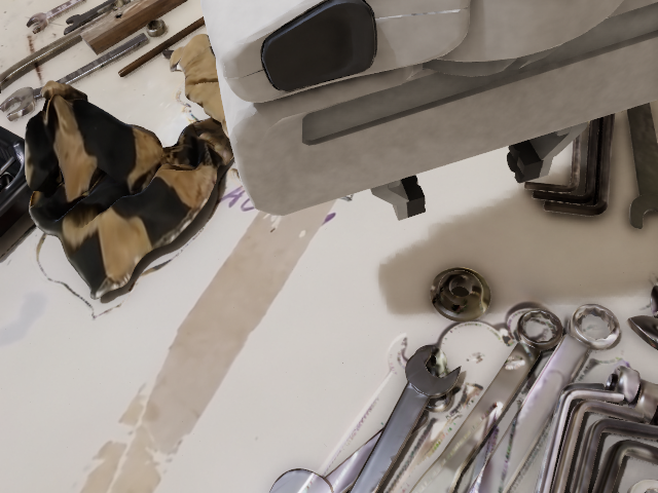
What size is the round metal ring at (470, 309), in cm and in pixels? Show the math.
True size ≈ 3.9 cm
Opposite edges: (429, 294), (491, 294)
Size in the image = 491 - 429 = 62 px
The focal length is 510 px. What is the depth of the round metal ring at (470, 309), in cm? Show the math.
Distance = focal length · true size / size in the image = 510 · 3.9 / 62 = 32.1 cm
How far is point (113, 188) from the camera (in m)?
0.389
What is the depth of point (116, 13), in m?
0.560
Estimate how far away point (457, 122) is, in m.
0.193
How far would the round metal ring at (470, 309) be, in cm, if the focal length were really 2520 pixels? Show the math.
Distance = focal length · true size / size in the image = 2520 · 3.9 / 62 = 158.5 cm
